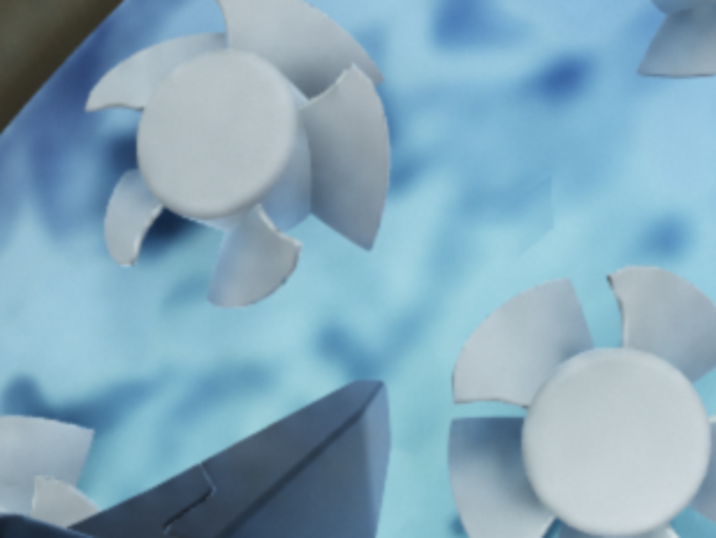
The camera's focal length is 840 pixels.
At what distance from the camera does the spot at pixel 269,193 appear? Approx. 11.1 cm
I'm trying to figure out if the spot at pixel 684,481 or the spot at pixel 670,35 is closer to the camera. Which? The spot at pixel 684,481
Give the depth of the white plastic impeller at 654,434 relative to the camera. Approx. 9.5 cm
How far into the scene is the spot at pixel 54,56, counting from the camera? Approx. 14.6 cm
